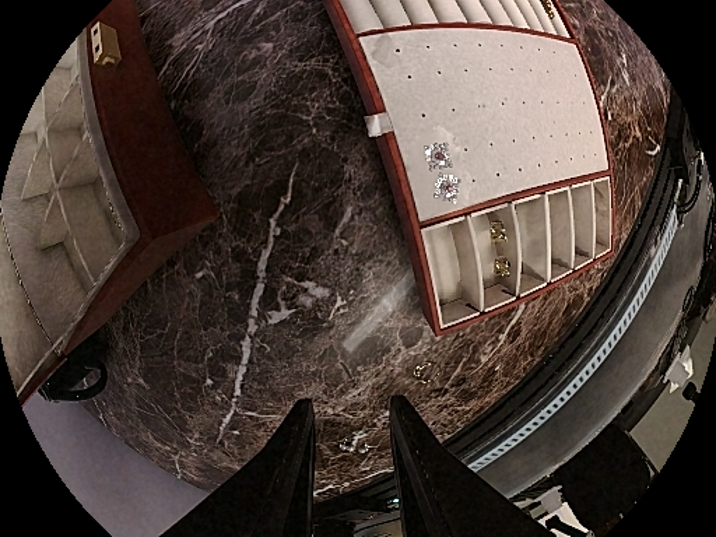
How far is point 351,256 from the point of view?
0.134 metres

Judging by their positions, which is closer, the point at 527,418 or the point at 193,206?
the point at 193,206

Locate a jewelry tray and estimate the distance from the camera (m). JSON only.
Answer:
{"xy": [519, 122], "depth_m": 0.089}

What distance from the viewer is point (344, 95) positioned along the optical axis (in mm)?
105

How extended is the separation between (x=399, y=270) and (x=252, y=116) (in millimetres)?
116

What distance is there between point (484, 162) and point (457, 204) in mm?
24

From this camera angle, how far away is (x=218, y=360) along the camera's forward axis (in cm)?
15.5

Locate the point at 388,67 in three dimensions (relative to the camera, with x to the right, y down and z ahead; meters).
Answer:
(0.012, -0.083, 0.080)

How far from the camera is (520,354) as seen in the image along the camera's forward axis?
0.550 ft

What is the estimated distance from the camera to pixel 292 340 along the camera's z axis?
0.150 m

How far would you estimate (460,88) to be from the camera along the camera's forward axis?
0.084 meters

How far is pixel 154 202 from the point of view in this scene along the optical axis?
7.3cm

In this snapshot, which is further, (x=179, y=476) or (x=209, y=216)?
(x=179, y=476)

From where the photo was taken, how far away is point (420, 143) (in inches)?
3.64

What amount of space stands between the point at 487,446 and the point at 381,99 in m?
0.335

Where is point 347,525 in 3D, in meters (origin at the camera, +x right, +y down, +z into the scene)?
(-0.016, 0.384, 0.234)

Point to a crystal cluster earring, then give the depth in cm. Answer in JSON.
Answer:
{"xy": [448, 179], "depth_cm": 9.7}

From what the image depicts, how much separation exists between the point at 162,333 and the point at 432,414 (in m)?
0.229

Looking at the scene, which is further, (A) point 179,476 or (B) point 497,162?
(A) point 179,476

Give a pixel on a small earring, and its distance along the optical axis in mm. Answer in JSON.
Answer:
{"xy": [439, 157], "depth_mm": 92}
